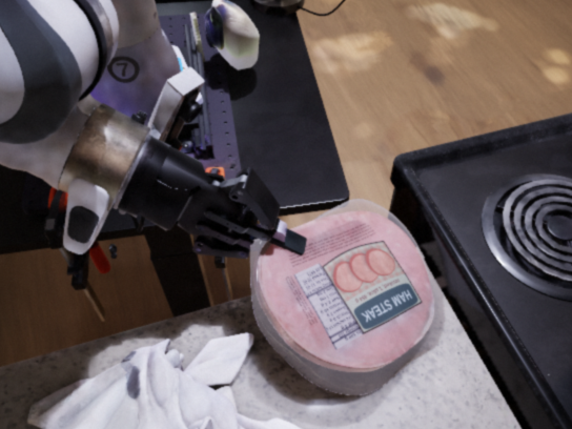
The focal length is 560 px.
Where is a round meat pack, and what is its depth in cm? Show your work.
Location: (320, 313)
Opposite edges: (313, 220), (381, 386)
Span in pixels = sqrt((381 - 313)**2 + (386 - 220)**2) = 179 px
True span ~ 18.4 cm
Depth = focal length * true span / span in pixels = 560 * 18.4 / 179 = 57.6 cm
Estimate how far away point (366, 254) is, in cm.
61.0
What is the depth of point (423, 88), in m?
2.241
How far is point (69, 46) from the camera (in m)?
0.379
